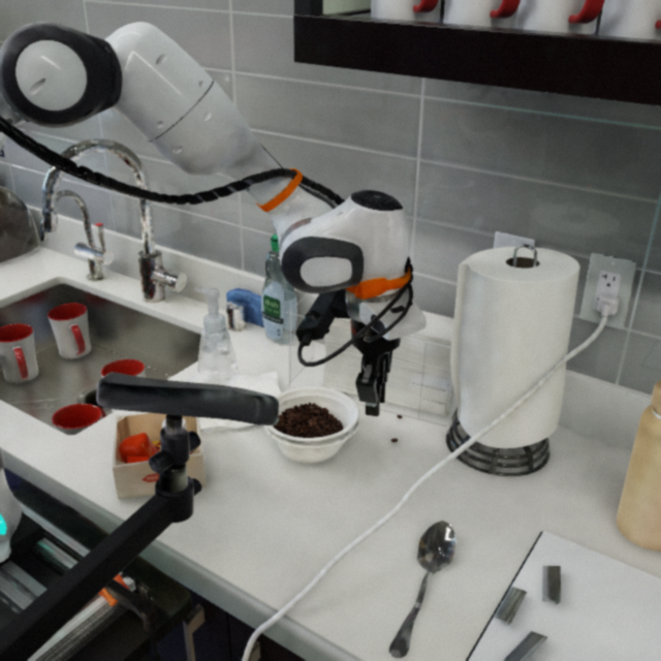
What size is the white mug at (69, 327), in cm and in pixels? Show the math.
Actual span ≈ 13.6 cm
Endpoints: (65, 303), (74, 358)
Apparent span = √((74 - 65)² + (358 - 303)²) = 56 px
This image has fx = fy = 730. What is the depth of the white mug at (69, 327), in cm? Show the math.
Distance from the camera = focal length × actual span / apparent span = 730 × 13.6 / 56 = 177.3 cm
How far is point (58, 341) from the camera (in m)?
1.75
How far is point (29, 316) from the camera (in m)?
1.75
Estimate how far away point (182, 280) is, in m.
1.61
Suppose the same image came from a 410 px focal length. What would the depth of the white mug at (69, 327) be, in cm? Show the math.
Distance from the camera = focal length × actual span / apparent span = 410 × 13.6 / 56 = 99.6 cm
